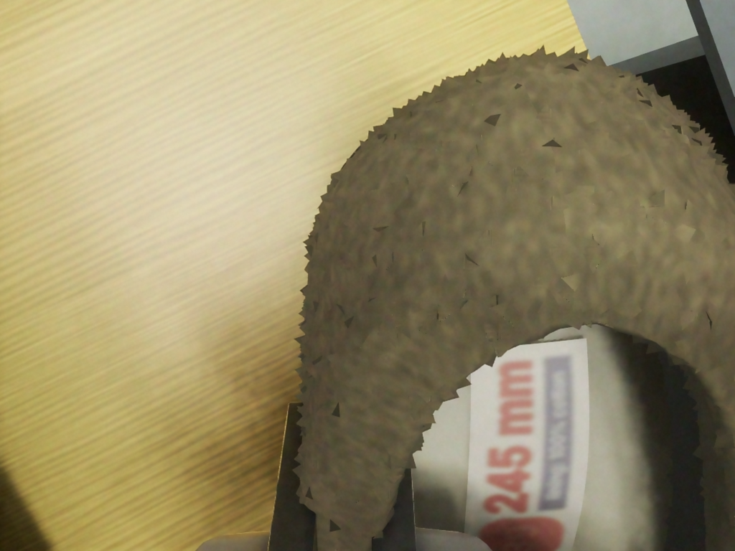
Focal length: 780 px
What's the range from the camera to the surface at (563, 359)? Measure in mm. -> 137 mm.
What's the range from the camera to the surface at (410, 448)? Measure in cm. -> 10.2 cm.
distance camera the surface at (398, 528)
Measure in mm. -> 117 mm.
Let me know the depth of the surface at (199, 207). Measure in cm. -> 38.8 cm.
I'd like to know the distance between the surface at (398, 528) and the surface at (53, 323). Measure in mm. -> 314 mm.
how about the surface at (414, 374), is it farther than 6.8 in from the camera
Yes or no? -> No.
